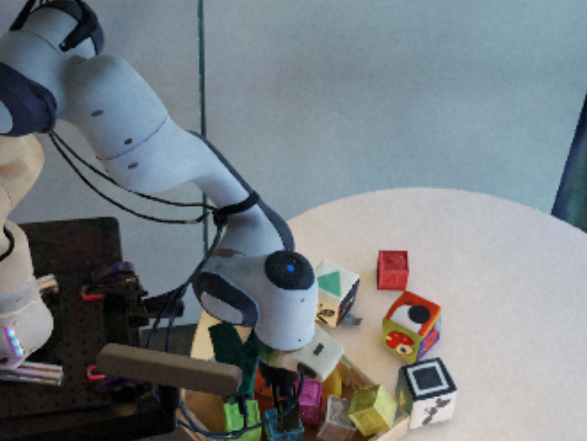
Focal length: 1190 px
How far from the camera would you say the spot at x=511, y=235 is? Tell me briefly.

Close to 2.31 m.

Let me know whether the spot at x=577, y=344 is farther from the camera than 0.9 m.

Yes.

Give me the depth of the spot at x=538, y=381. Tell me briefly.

Looks like 2.07 m.

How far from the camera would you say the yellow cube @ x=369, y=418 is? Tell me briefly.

Around 1.91 m.

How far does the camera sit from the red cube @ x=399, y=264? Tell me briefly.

Close to 2.17 m.

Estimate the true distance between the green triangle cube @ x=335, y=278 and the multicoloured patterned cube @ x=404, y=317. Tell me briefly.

Roughly 0.15 m.

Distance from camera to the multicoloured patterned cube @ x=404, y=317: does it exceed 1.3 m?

Yes.

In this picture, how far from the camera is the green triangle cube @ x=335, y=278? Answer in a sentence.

It's about 2.10 m away.

